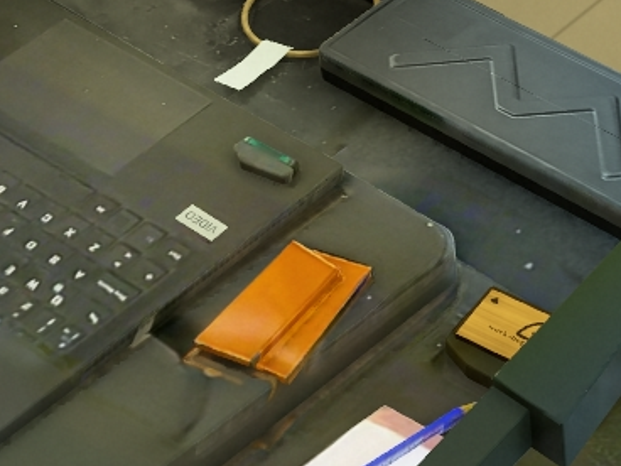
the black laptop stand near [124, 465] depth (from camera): 1.14 m
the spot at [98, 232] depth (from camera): 1.24 m
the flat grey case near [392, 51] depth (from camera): 1.35 m
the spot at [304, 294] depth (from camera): 1.20 m
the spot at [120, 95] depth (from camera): 1.33 m
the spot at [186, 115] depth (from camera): 1.31 m
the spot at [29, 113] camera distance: 1.32 m
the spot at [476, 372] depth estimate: 1.18 m
